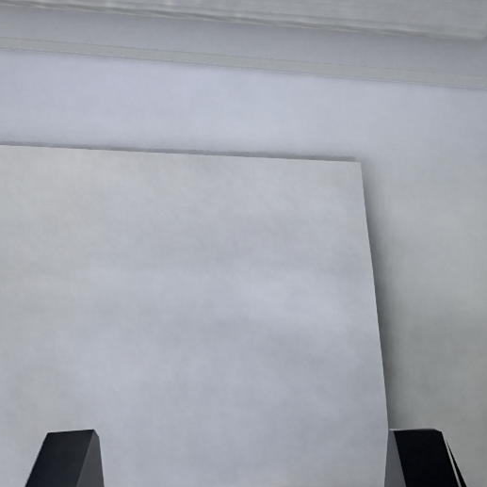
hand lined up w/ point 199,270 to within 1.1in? Yes.
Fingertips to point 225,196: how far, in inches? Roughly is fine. 3in.
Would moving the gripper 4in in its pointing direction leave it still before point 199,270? No.
